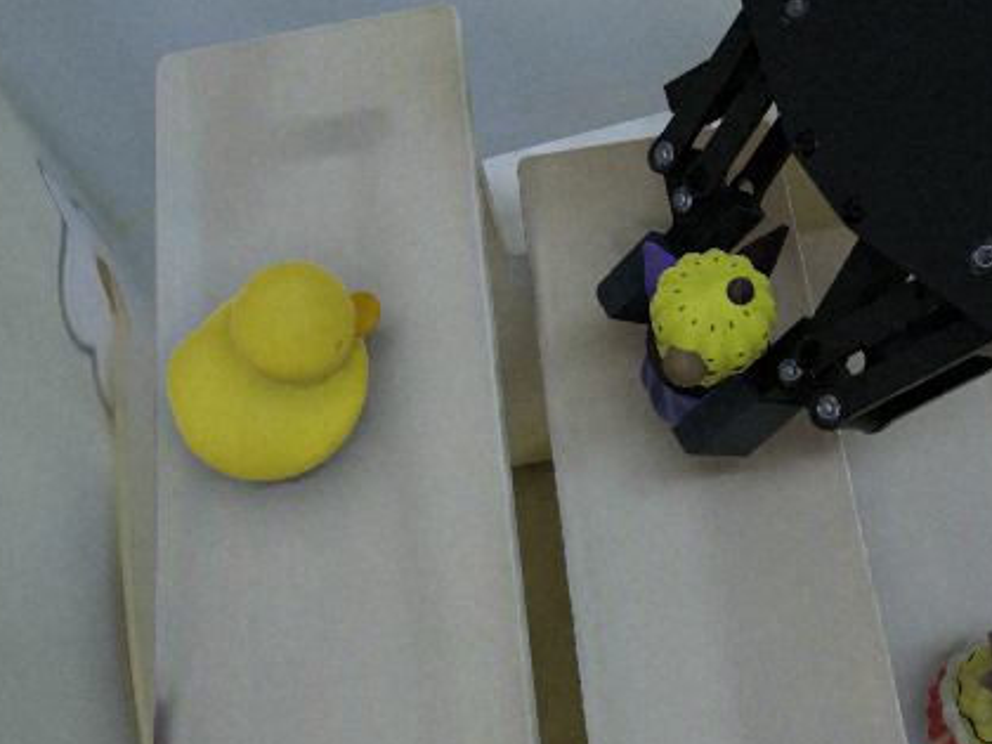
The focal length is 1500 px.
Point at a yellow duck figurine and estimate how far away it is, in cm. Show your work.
Location: (232, 414)
Opposite edges: (198, 455), (363, 290)
Span in the image = √((363 − 198)² + (455 − 290)²) = 233 px
Actual span ≈ 4.0 cm
Depth = focal length × actual span / span in the image = 1500 × 4.0 / 233 = 25.8 cm
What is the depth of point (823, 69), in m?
0.265
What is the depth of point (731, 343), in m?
0.265
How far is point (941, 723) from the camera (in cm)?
34.4
